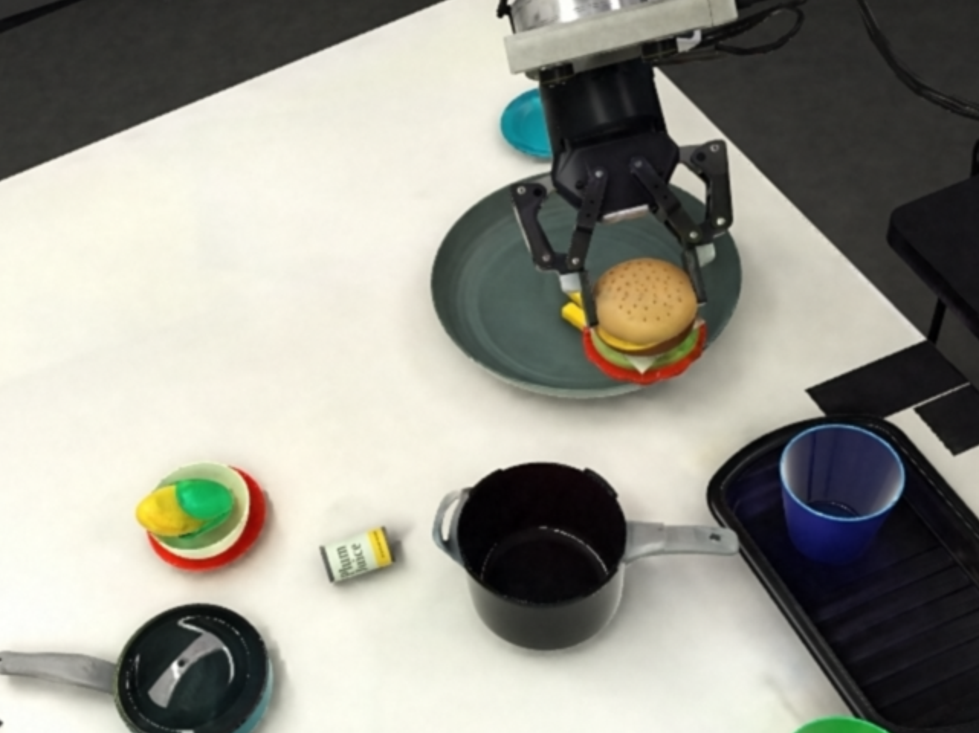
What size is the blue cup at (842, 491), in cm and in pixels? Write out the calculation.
Physical size ≈ 9.6 cm
Edge pixels: (842, 424), (842, 561)
Size in the image = 561 - 424 = 137 px
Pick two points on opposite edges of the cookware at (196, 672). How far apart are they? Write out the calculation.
Physical size ≈ 11.2 cm
Edge pixels: (113, 677), (267, 668)
Size in the image = √((267 - 113)² + (677 - 668)²) = 154 px
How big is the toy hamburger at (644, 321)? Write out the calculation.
Physical size ≈ 8.3 cm
Edge pixels: (644, 258), (644, 384)
Size in the image = 384 - 258 = 126 px
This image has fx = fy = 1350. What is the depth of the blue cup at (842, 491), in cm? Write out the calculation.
Distance from the camera = focal length × physical size / size in the image = 1350 × 9.6 / 137 = 94.6 cm
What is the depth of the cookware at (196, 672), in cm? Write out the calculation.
Distance from the camera = focal length × physical size / size in the image = 1350 × 11.2 / 154 = 98.2 cm
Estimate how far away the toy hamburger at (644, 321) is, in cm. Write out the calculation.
Distance from the camera = focal length × physical size / size in the image = 1350 × 8.3 / 126 = 88.9 cm
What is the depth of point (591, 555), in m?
0.990
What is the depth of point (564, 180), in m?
0.889
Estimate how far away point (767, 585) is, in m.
0.924
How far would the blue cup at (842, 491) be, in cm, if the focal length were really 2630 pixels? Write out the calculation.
Distance from the camera = focal length × physical size / size in the image = 2630 × 9.6 / 137 = 184.3 cm
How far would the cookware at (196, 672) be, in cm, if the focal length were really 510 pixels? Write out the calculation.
Distance from the camera = focal length × physical size / size in the image = 510 × 11.2 / 154 = 37.1 cm
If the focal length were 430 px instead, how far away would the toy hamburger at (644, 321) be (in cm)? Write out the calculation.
Distance from the camera = focal length × physical size / size in the image = 430 × 8.3 / 126 = 28.3 cm
